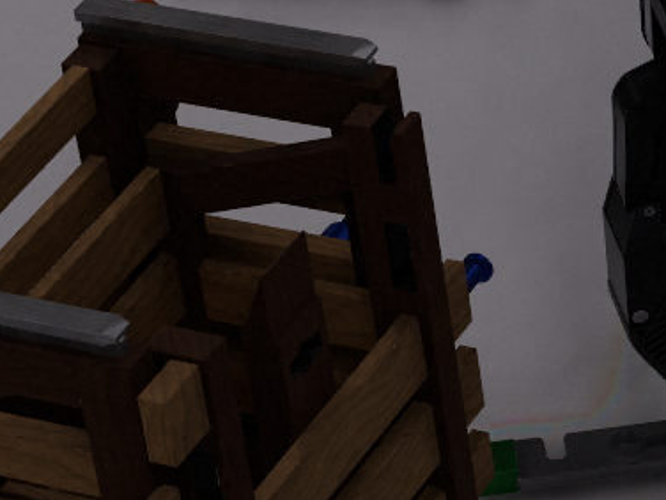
distance point (32,39) and the long flat bar at (663,454) Answer: I'd say 1.3 feet.
Tell me how far into the scene the long flat bar at (663,454) sits, measured from the camera. Answer: Depth: 5.2 feet.
For this image, determine the depth of point (201,266). Answer: About 4.9 feet.
Need depth of point (105,190) from the camera. Answer: Around 4.8 feet.
farther from camera: point (321,160) than point (32,39)? (Y/N) Answer: N
In this picture, how far from the camera is point (631,91)? Answer: Estimated at 4.8 feet.
